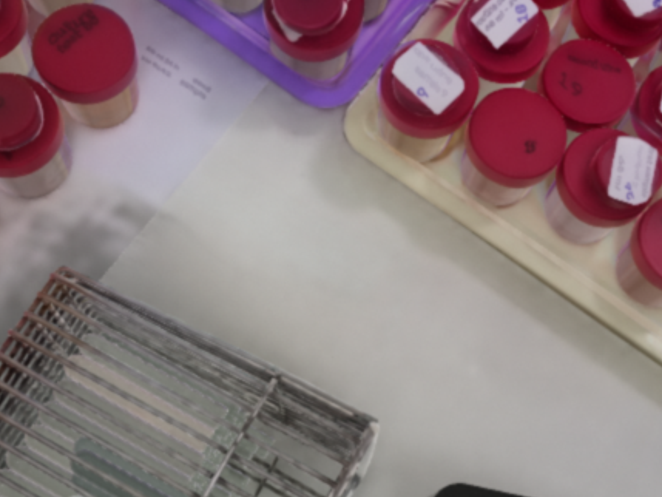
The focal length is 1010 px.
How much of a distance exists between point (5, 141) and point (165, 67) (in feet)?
0.42

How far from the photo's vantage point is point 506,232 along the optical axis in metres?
0.56

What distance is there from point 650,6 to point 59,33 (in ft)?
1.06

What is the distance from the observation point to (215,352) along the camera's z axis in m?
0.43

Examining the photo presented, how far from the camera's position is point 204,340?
41.9cm

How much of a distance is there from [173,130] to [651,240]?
0.914 ft

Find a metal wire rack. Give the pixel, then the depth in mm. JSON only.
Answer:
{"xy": [349, 423], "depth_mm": 428}

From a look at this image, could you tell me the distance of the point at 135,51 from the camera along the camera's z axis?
545mm

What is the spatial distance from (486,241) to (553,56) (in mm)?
110

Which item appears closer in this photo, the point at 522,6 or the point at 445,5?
the point at 522,6

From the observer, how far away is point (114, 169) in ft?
1.92

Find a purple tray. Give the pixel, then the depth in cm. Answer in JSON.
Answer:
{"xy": [397, 25], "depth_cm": 59.8}

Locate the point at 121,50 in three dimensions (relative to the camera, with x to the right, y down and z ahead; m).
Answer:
(-0.111, -0.106, 0.544)

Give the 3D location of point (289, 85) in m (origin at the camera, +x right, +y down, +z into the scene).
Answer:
(-0.024, -0.094, 0.582)

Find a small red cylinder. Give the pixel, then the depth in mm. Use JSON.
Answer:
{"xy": [303, 0], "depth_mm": 538}

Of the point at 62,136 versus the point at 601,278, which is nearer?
the point at 62,136

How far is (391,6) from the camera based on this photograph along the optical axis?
0.62m

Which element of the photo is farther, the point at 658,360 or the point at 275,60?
the point at 275,60

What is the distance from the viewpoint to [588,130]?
0.54 metres

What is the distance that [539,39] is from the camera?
55.8cm
